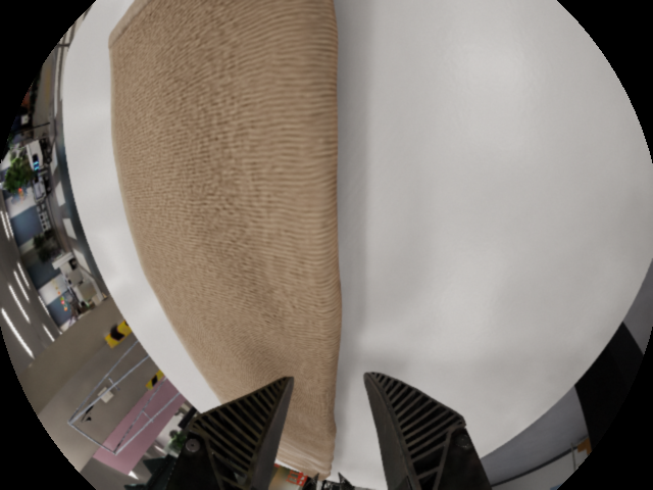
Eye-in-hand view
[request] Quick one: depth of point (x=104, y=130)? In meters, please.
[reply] 0.113 m
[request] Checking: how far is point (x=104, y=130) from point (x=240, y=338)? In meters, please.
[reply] 0.205 m
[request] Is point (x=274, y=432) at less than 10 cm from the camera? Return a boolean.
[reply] true
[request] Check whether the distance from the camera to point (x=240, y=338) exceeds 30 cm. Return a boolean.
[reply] false
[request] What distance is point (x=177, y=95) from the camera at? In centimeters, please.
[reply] 7.0 cm
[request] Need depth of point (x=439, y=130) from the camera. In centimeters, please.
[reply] 6.3 cm
